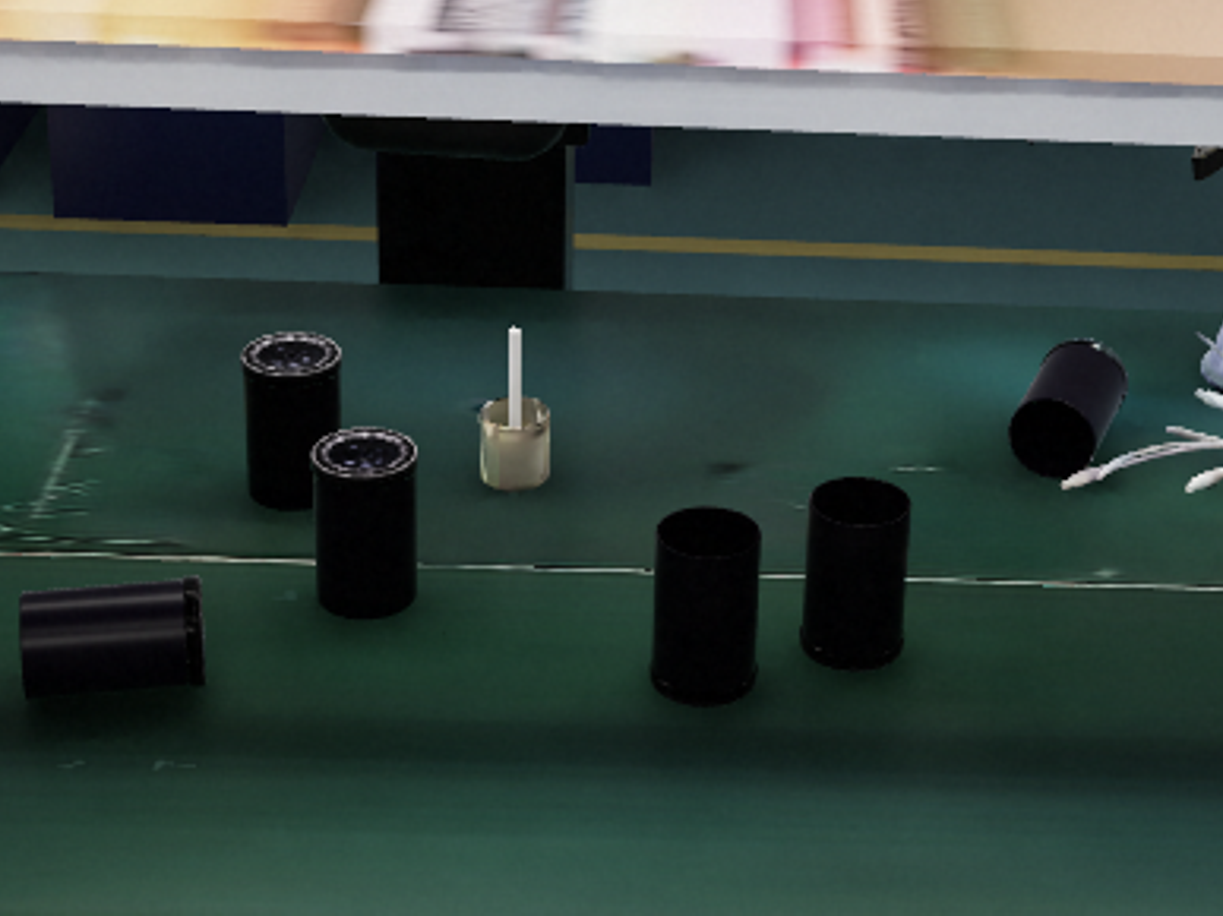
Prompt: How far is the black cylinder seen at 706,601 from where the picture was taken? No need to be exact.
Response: About 1.6 m from the camera.

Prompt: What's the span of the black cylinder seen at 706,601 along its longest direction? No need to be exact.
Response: About 0.1 m.

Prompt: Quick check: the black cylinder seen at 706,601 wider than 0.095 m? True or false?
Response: false

